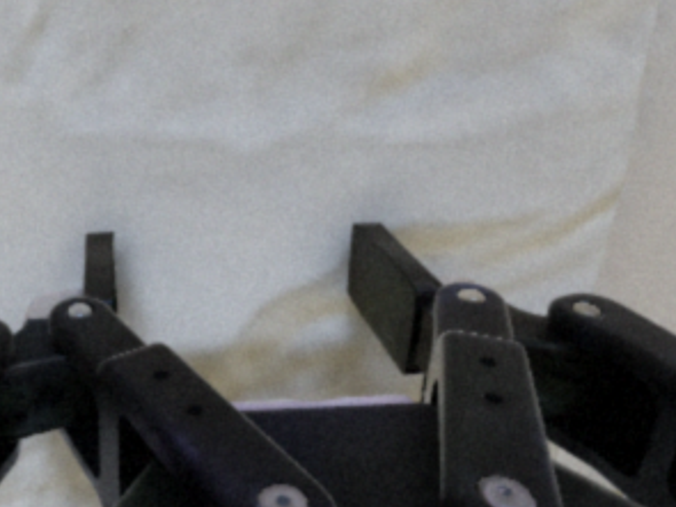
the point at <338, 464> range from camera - 9.2 cm.
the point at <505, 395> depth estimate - 10.2 cm.
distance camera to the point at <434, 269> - 19.7 cm.
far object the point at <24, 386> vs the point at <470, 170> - The point at <470, 170>.
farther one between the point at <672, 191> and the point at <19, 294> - The point at <672, 191>.
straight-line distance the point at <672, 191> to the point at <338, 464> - 22.5 cm.
